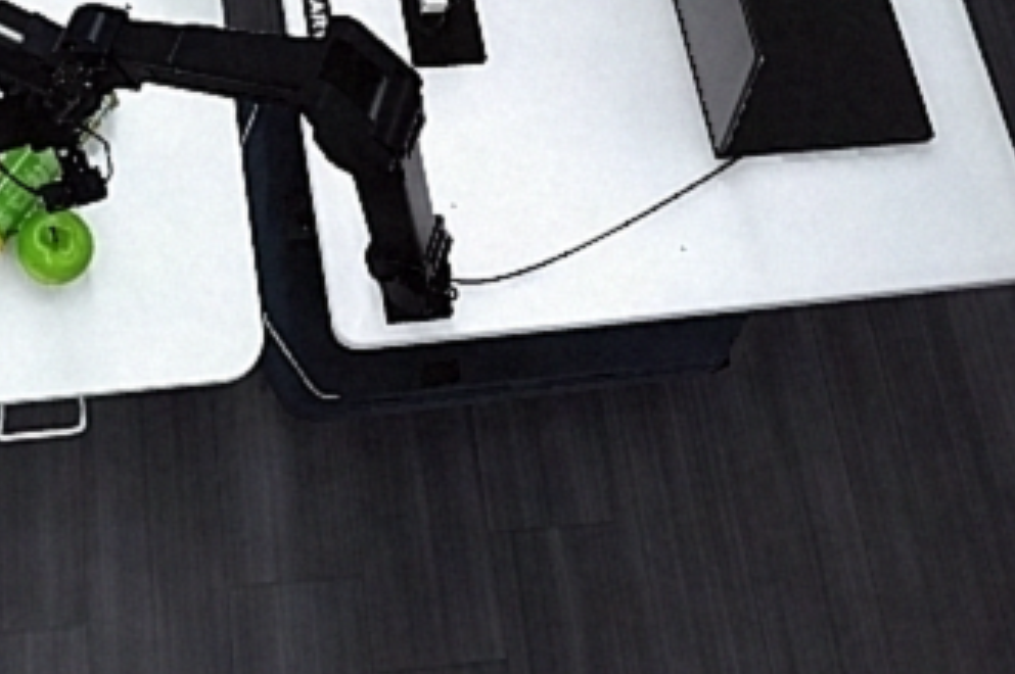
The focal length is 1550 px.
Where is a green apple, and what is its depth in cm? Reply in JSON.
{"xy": [72, 246], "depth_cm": 154.8}
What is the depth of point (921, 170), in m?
1.723
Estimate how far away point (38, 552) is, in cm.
212.4
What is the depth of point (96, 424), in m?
2.209
